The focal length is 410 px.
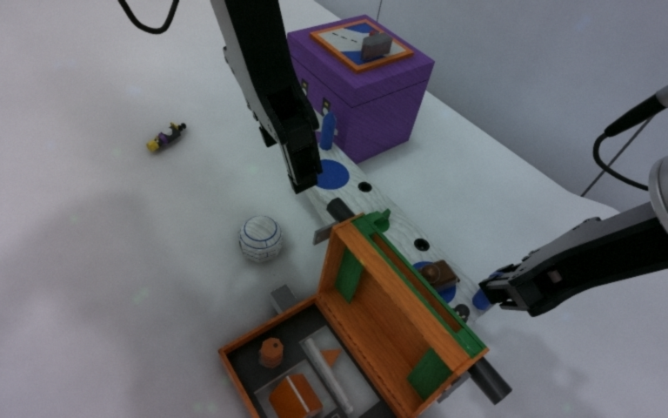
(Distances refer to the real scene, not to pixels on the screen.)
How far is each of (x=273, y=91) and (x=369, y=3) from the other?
531mm

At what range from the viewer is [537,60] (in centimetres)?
49.1

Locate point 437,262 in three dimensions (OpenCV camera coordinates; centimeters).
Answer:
(8.4, 4.3, 33.0)

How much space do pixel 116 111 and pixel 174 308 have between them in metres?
0.280

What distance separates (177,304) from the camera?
0.342 metres

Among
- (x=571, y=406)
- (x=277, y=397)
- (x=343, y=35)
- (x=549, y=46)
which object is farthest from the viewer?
(x=549, y=46)

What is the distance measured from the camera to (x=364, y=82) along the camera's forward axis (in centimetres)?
39.3

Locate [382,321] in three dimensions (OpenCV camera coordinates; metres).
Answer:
(0.038, 0.088, 0.319)

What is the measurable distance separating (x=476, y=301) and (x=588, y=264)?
117 mm

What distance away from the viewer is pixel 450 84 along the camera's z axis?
0.604 m

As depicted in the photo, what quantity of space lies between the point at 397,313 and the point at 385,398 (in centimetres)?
6.3

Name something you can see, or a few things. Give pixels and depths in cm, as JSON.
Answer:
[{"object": "orange octagonal block", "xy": [274, 351], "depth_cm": 30.1}, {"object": "map", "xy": [346, 46], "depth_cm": 42.4}, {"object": "tent", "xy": [296, 391], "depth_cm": 28.0}, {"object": "igloo", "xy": [259, 235], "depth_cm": 36.2}, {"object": "seal", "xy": [374, 49], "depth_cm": 40.4}, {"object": "case", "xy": [388, 319], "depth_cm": 31.0}]

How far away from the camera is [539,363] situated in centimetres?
34.8

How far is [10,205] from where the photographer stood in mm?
385

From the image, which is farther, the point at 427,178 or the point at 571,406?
the point at 427,178

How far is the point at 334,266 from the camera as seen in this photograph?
0.318 meters

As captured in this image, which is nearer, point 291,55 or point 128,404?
point 128,404

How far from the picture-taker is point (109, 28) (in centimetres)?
60.7
